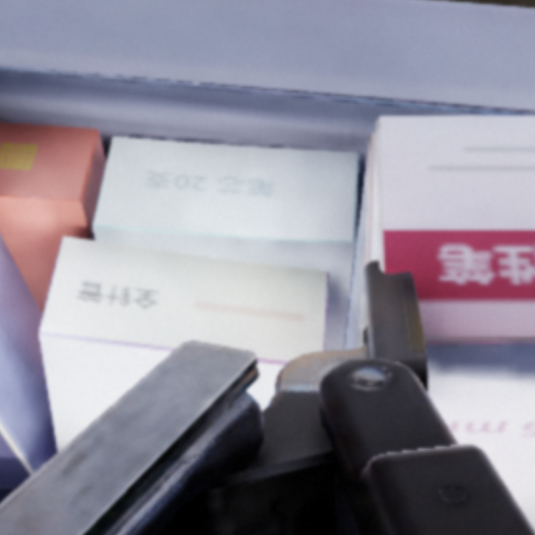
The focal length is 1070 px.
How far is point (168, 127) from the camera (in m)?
0.28
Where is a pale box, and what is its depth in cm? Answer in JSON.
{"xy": [251, 208], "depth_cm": 27.0}
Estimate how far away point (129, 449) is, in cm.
10.2
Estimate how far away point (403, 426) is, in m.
0.11
